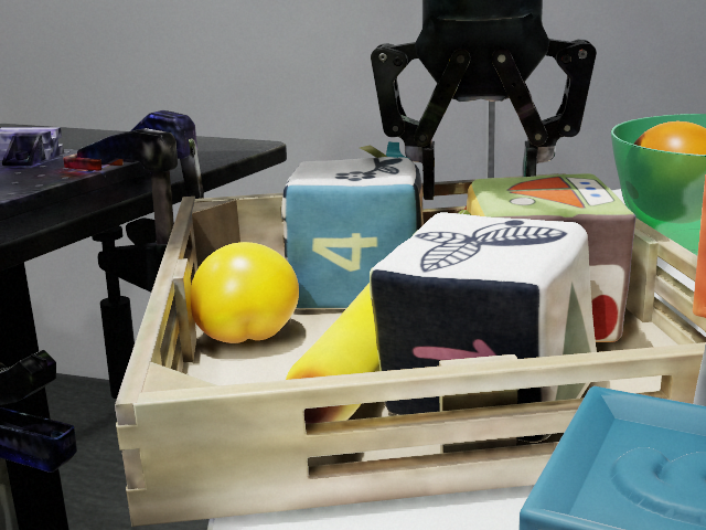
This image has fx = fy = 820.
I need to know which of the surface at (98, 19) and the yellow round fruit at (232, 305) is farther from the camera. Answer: the surface at (98, 19)
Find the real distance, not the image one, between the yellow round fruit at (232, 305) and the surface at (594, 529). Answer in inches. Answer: 12.3 in
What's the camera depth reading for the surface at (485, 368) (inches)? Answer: 12.5 in
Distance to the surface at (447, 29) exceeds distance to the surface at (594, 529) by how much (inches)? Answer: 14.8 in
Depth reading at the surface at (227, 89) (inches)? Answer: 65.8 in
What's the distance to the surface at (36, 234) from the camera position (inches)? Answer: 20.9 in
